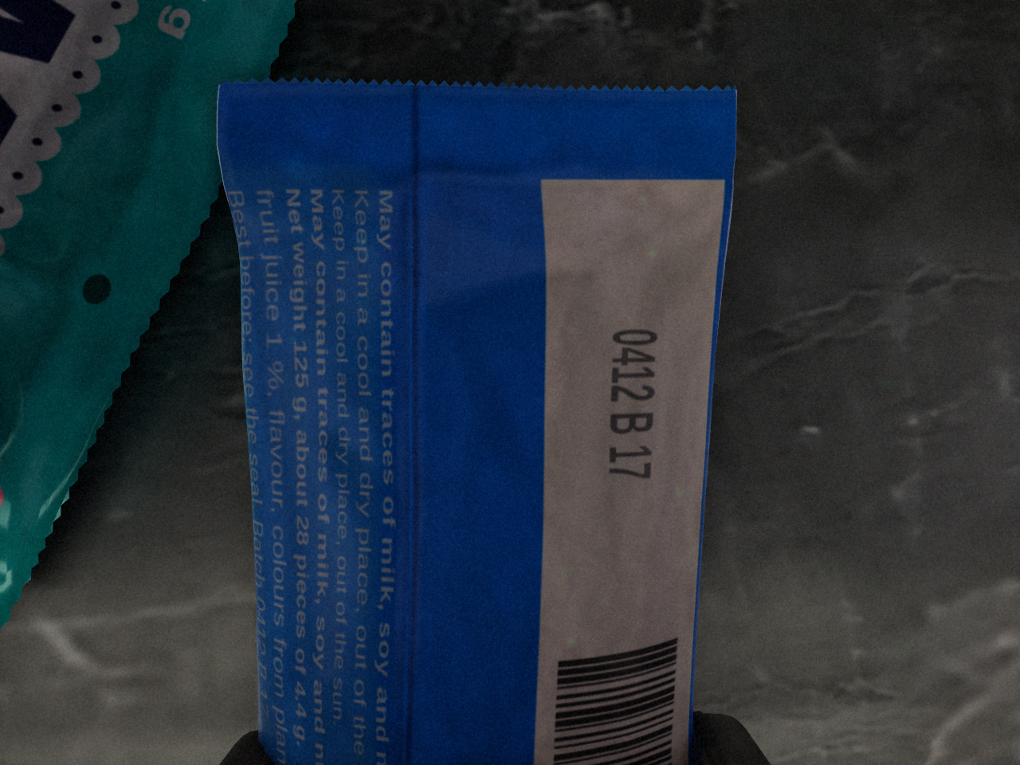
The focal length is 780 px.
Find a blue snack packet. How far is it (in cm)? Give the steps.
Pixel: (530, 344)
Opposite edges: (246, 421), (710, 421)
Size in pixels = 710 - 246 = 464 px
Real size ≈ 5.1 cm
Depth = focal length × real size / size in pixels = 780 × 5.1 / 464 = 8.6 cm
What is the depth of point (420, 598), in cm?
7.9
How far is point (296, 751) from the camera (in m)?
0.085
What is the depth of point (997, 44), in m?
0.136
